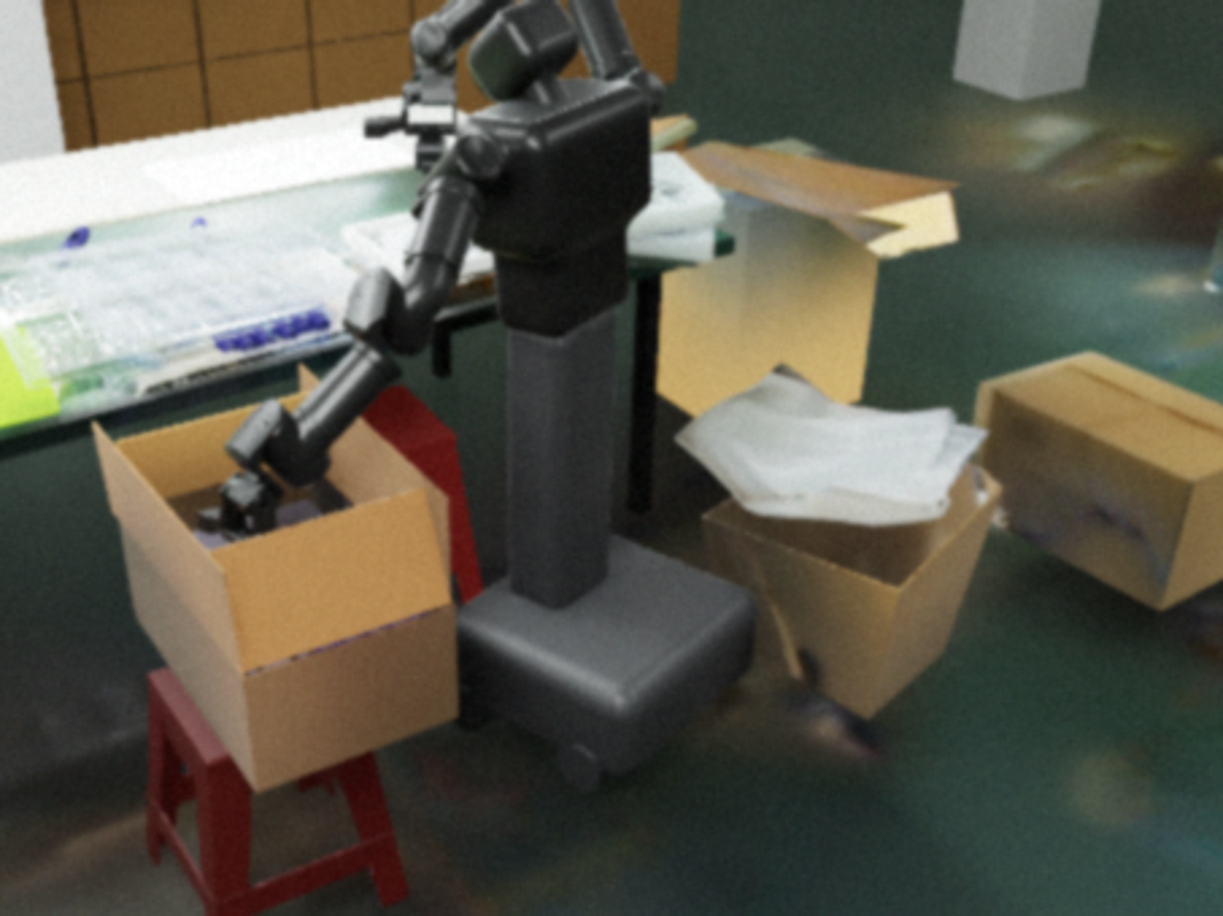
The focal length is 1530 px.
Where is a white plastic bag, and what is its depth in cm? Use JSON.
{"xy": [908, 471], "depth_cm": 317.4}
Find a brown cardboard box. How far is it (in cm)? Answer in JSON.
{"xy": [260, 612], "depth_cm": 216.0}
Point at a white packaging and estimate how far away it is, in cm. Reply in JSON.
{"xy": [676, 255], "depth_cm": 304.4}
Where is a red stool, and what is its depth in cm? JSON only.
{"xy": [220, 817], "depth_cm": 237.9}
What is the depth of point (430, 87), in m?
2.81
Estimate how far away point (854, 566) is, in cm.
350.5
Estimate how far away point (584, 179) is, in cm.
250.3
